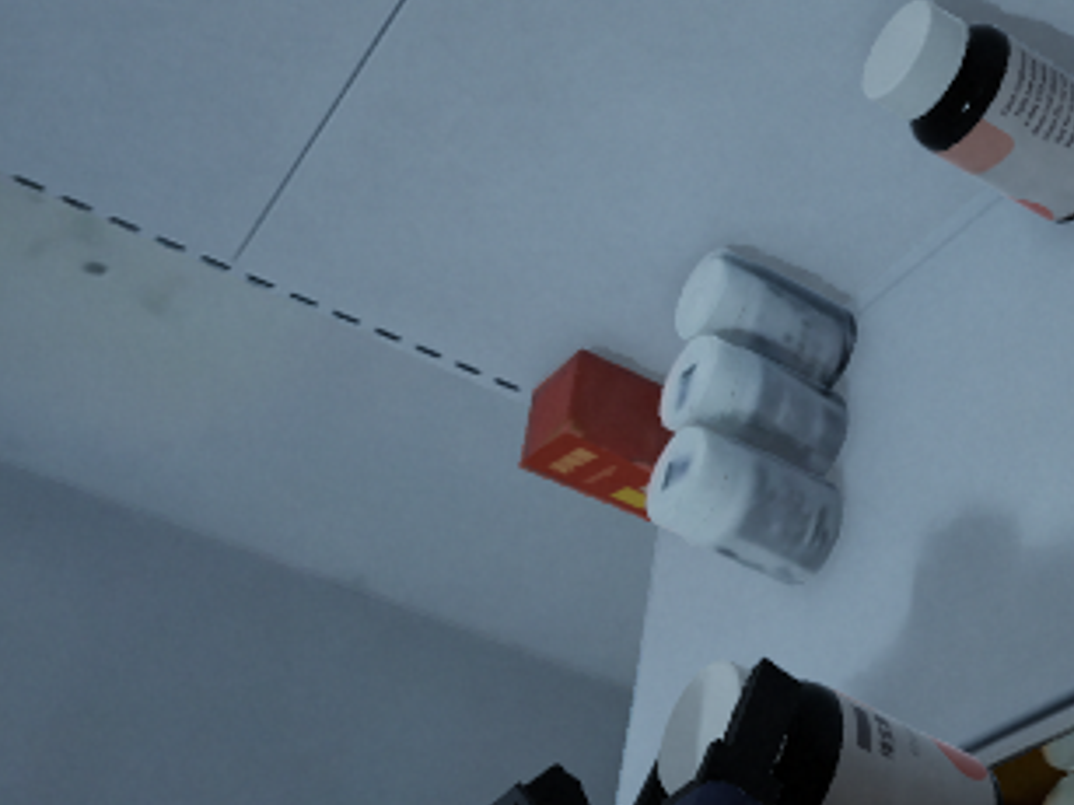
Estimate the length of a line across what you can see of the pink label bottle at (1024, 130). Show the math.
Real size ≈ 5.9 cm
Endpoints: (991, 188), (1063, 66)
Size in pixels = √((1063 - 991)² + (188 - 66)²) = 142 px
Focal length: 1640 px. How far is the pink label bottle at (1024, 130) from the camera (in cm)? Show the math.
Distance = focal length × real size / size in pixels = 1640 × 5.9 / 142 = 68.1 cm
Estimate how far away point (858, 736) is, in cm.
53.2
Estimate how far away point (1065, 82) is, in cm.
69.3
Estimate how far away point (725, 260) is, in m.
0.825
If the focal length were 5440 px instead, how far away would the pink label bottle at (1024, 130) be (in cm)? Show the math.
Distance = focal length × real size / size in pixels = 5440 × 5.9 / 142 = 226.0 cm
